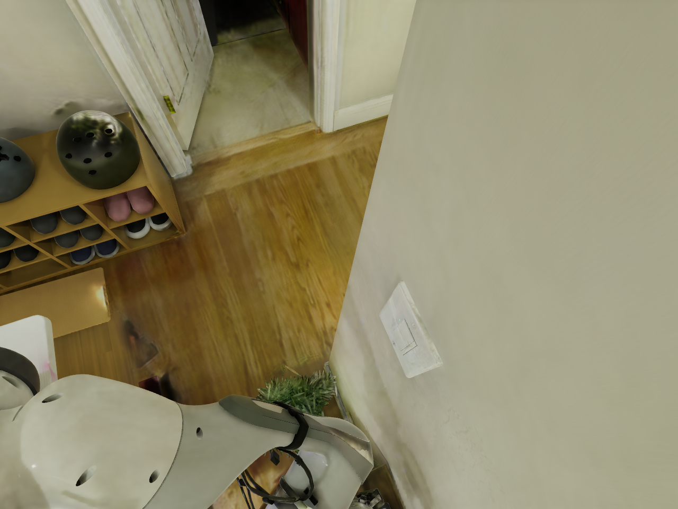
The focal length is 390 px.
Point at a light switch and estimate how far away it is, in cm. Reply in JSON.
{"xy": [428, 357], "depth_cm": 34.9}
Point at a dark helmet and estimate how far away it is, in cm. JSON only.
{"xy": [88, 157], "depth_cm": 129.4}
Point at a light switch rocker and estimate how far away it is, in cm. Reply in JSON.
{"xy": [403, 331], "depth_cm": 39.0}
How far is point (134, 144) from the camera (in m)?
1.41
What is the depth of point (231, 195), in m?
1.95
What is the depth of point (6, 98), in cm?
133.3
